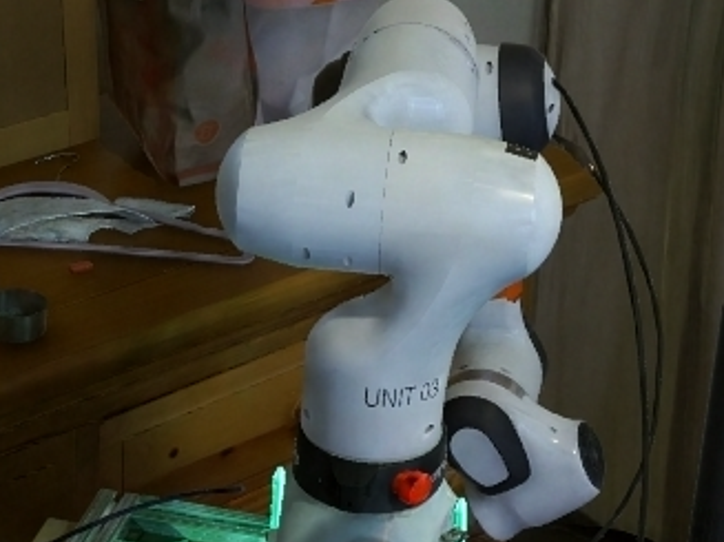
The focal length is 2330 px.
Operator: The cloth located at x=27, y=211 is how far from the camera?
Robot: 2.3 metres
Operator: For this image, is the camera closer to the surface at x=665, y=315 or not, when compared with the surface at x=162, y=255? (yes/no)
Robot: no
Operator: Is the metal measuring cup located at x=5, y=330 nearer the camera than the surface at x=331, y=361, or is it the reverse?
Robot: the surface at x=331, y=361
